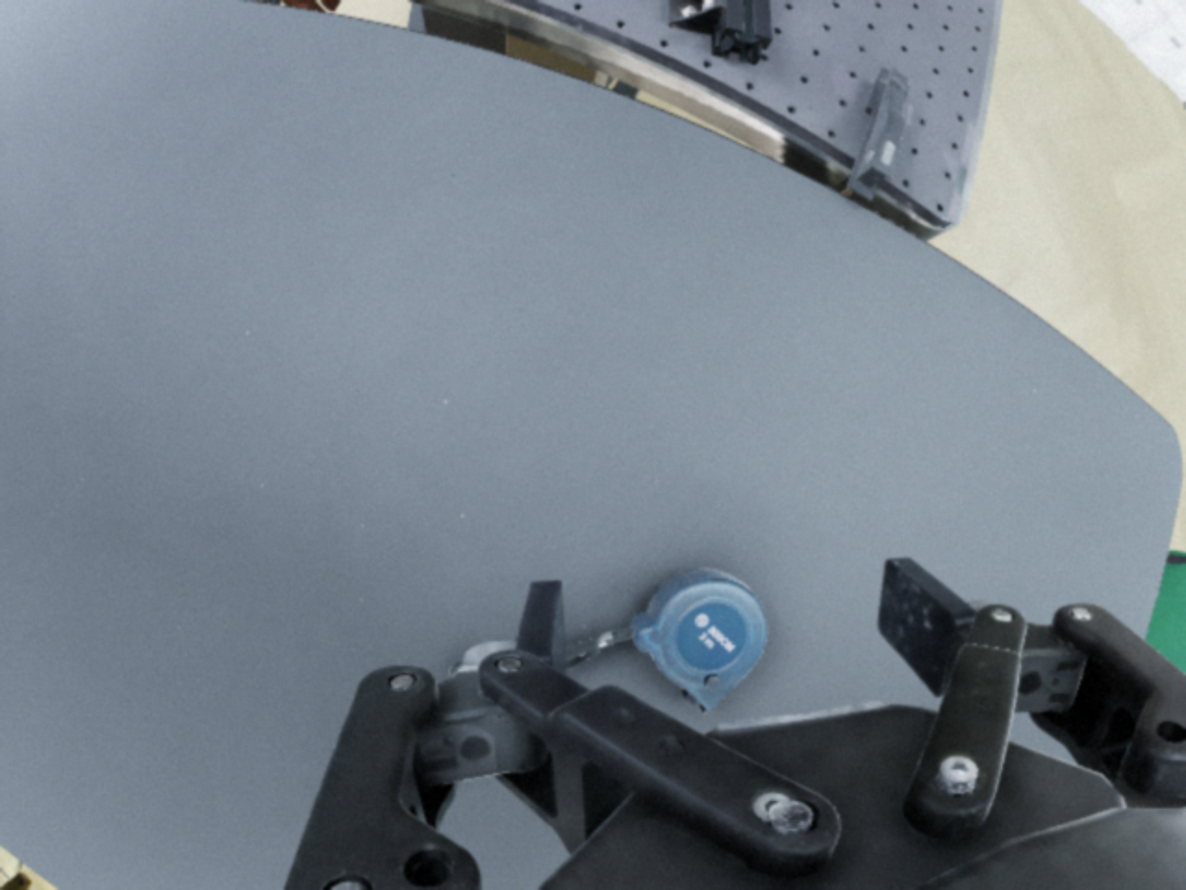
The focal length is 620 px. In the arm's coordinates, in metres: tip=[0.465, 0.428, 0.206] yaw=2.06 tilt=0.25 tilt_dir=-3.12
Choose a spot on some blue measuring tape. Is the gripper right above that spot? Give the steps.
Blue measuring tape: at (708, 646)
Going straight down, the gripper lands at: (625, 526)
Error right in the picture ≈ 0.035 m
Error up in the picture ≈ -0.058 m
Picture right, in the arm's axes = (cos(yaw), sin(yaw)) = (cos(2.06), sin(2.06)) = (-0.470, 0.883)
Picture up, in the arm's axes = (-sin(yaw), cos(yaw)) = (-0.883, -0.470)
Move = error right × picture right + error up × picture up = 0.035 × (-0.470, 0.883) + (-0.058) × (-0.883, -0.470) = (0.035, 0.058) m
Goal = tip + move = (0.465, 0.428) + (0.035, 0.058) = (0.500, 0.486) m
Length of the move = √(0.035² + 0.058²) = 0.068 m
Lined up (within 0.02 m)? 0.068 ≥ 0.02, so no
